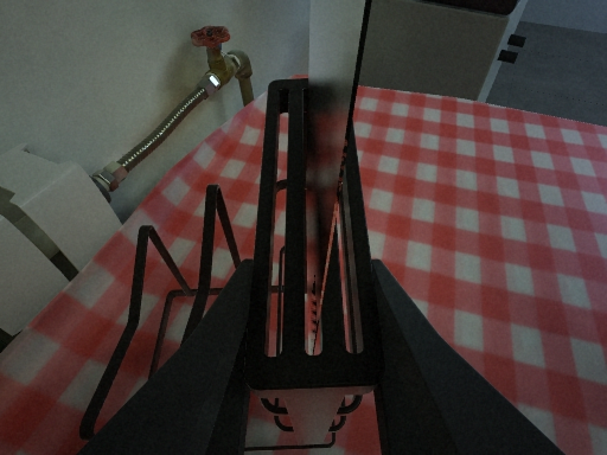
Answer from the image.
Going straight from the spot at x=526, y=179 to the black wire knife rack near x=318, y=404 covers 48.9 centimetres.
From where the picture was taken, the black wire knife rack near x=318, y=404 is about 10.1 centimetres away.
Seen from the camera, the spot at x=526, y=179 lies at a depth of 47.3 centimetres.
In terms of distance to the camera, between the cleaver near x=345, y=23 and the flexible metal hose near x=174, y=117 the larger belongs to the flexible metal hose.
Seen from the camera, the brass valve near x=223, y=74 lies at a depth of 49.3 centimetres.
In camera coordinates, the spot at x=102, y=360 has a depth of 31.3 centimetres.
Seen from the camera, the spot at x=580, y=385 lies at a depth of 30.0 centimetres.
